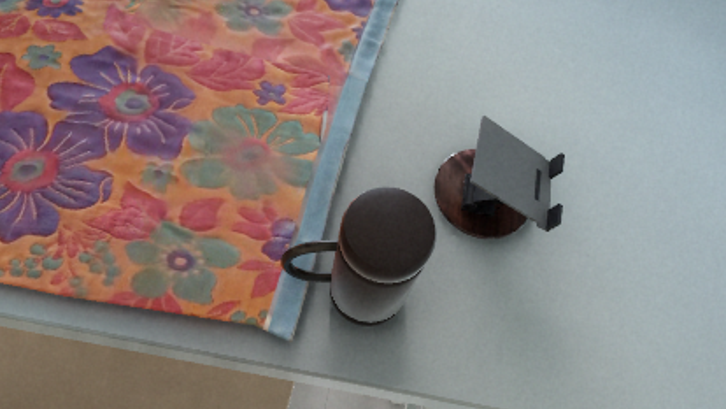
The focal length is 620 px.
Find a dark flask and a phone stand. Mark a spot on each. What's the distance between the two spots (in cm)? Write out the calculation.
Dark flask: at (365, 311), depth ≈ 47.6 cm
Phone stand: at (483, 202), depth ≈ 57.0 cm
Difference across the image ≈ 12.9 cm
Depth difference = 57.0 - 47.6 = 9.4 cm
Straight-line distance = √(difference across the image² + depth difference²) = √(12.9² + 9.4²) = 16.0 cm
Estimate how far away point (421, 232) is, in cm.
42.0
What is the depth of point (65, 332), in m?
0.470
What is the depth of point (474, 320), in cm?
53.9
